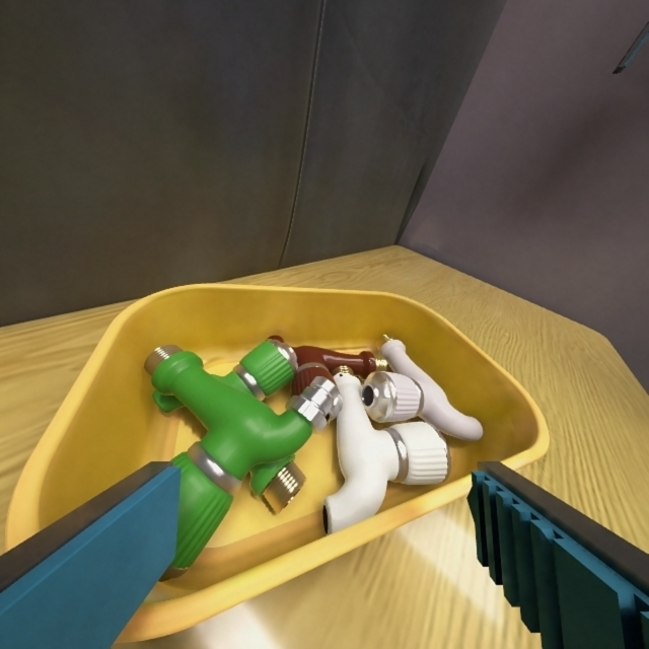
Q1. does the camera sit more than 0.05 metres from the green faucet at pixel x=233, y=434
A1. yes

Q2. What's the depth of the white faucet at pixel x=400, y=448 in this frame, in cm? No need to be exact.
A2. 13 centimetres

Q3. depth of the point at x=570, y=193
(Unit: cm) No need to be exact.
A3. 46 centimetres

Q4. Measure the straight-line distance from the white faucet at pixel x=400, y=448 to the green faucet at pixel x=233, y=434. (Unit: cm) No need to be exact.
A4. 9 centimetres

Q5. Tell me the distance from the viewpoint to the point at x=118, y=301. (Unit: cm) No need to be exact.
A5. 22 centimetres

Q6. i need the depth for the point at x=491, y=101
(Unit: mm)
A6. 483 millimetres

